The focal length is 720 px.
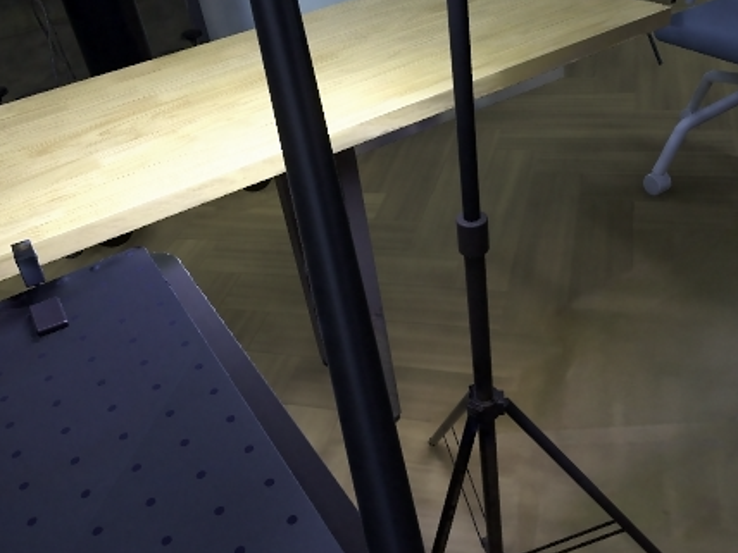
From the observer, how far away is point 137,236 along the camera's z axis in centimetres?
216.3

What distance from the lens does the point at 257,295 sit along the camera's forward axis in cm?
184.1

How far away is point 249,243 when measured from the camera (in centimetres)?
204.2

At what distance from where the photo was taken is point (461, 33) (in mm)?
611

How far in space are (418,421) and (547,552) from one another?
36.3cm

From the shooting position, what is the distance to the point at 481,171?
2174 millimetres

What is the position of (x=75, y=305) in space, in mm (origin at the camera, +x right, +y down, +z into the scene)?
(-232, 23, 575)

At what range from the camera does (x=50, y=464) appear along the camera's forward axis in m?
0.44

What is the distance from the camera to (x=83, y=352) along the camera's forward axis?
52.5 centimetres

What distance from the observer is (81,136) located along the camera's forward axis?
1.04 metres

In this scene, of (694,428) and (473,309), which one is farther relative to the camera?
(694,428)

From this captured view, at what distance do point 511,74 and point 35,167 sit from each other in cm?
67.2

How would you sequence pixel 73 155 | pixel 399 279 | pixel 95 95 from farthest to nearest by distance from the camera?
pixel 399 279, pixel 95 95, pixel 73 155

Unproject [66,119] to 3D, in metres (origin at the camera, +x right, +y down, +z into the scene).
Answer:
(-0.459, -0.239, 1.103)

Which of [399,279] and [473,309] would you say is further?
[399,279]

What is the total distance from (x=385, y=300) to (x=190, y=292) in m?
1.18

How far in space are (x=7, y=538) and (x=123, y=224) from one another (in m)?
0.51
